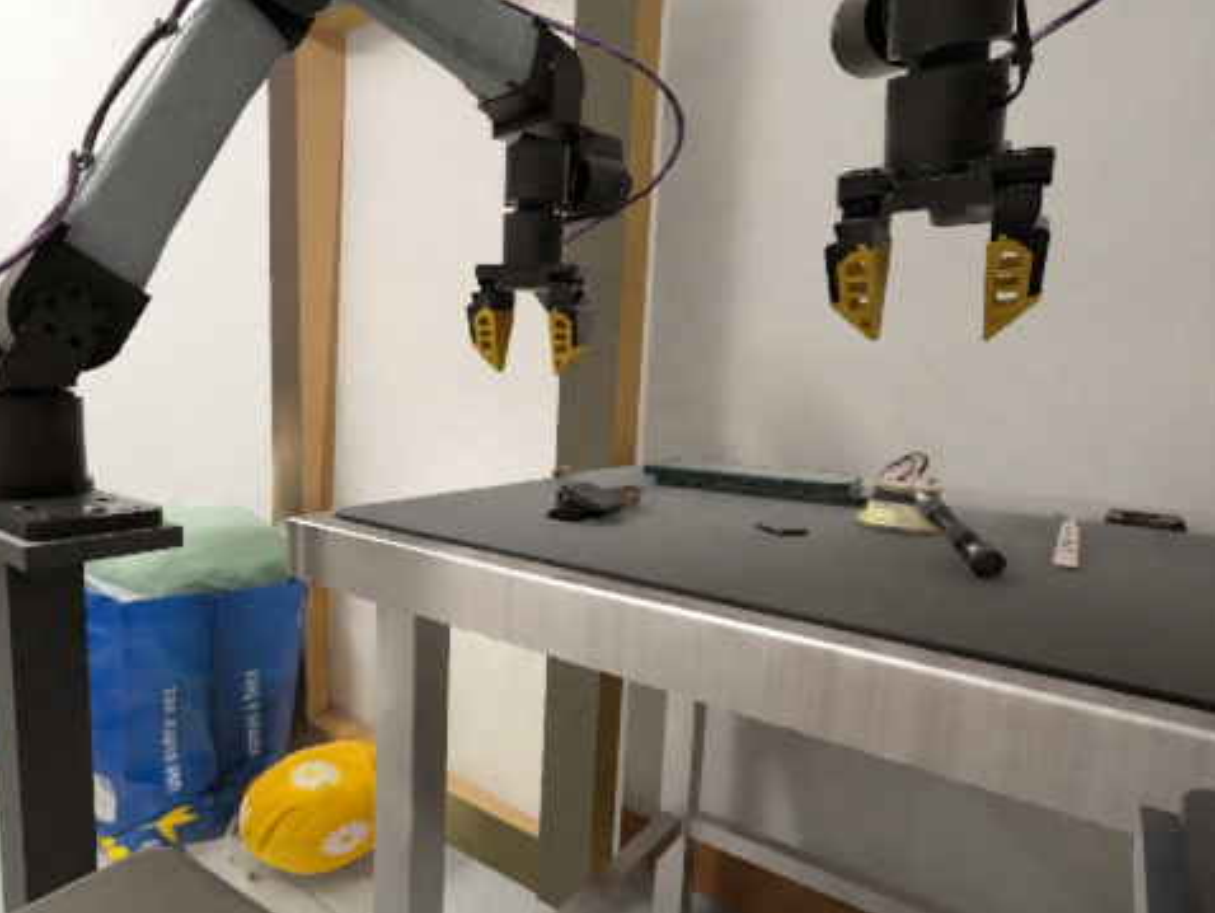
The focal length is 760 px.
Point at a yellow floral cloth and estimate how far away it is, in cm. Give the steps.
Position in the image: (329, 799)
Edge pixels: (307, 748), (307, 874)
Span in pixels = 874 - 748 = 126 px
Real span ~ 16.9 cm
Depth = focal length * real span / span in pixels = 760 * 16.9 / 126 = 101.9 cm
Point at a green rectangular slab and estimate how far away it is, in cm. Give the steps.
Position in the image: (692, 471)
Edge pixels: (643, 466), (858, 485)
Span in pixels = sqrt((858 - 643)**2 + (485 - 466)**2) = 216 px
Real span ~ 17.6 cm
Depth = focal length * real span / span in pixels = 760 * 17.6 / 216 = 61.9 cm
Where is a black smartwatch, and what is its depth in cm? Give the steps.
Position in the image: (601, 507)
Edge pixels: (560, 485), (616, 513)
Span in pixels = sqrt((616 - 560)**2 + (513 - 485)**2) = 63 px
Real span ~ 4.2 cm
Depth = focal length * real span / span in pixels = 760 * 4.2 / 63 = 50.7 cm
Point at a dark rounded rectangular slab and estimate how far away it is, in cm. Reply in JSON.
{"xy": [824, 499], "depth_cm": 60.2}
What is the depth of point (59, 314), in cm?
41.8
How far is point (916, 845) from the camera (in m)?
0.875
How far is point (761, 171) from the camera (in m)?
0.916
